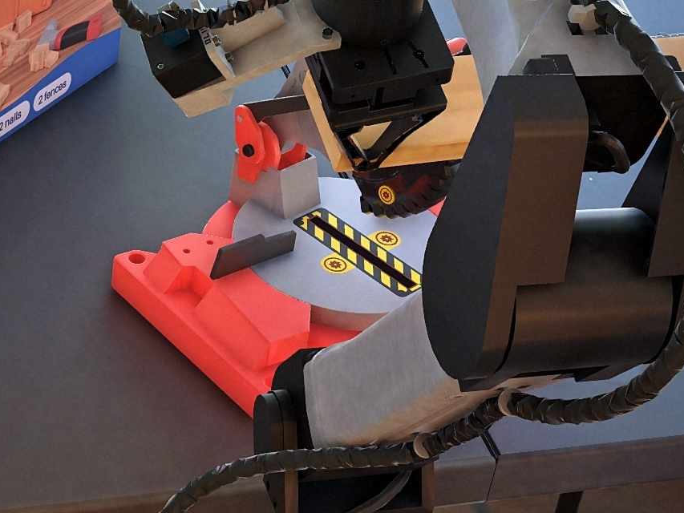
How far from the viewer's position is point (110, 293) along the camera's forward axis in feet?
3.950

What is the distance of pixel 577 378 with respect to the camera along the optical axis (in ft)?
2.445

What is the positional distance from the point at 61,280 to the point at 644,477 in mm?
401

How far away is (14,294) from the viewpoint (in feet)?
3.899

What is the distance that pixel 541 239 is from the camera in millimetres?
664

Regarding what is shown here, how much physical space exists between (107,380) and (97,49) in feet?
1.173

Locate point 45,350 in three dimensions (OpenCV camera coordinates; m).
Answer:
(-0.185, 0.059, 1.149)

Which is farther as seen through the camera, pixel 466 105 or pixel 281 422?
pixel 466 105

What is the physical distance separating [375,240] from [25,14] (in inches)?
11.72

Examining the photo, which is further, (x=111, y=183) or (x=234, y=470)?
(x=111, y=183)

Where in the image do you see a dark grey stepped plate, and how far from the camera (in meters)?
(258, 253), 1.175 meters

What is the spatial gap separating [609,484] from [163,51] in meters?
0.447

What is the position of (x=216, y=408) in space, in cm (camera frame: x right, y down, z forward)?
(-7.7, 9.3, 112.9)

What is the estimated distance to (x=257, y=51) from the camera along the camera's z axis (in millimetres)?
924

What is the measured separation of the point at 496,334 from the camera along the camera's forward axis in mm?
677

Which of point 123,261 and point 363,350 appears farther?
point 123,261

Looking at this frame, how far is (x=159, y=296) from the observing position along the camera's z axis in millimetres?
1168

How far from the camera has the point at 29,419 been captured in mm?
1096
